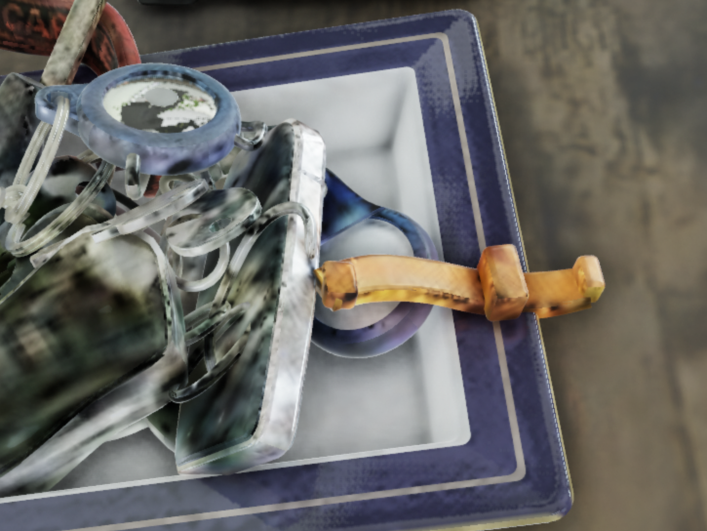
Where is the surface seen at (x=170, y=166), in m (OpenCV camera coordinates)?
(-0.039, -0.021, 0.267)

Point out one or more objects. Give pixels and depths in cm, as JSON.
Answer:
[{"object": "round key tag", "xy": [126, 100], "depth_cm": 27.6}]

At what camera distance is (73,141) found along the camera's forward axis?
0.322 metres

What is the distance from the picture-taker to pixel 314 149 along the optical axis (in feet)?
0.896

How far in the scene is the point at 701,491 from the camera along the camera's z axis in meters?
0.270

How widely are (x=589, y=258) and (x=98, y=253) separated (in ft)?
0.341

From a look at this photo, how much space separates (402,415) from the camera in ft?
0.928

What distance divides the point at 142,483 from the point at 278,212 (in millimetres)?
62

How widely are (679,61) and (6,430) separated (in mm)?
201

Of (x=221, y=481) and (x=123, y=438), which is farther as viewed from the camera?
(x=123, y=438)

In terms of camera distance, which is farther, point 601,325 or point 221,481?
point 601,325

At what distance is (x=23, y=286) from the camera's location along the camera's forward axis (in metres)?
0.263

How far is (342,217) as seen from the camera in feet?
0.936

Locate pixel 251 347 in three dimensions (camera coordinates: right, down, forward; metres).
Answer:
(-0.020, 0.016, 0.251)

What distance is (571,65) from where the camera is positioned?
34.4 centimetres

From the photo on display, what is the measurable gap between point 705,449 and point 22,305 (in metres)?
0.150

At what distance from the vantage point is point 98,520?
0.829ft
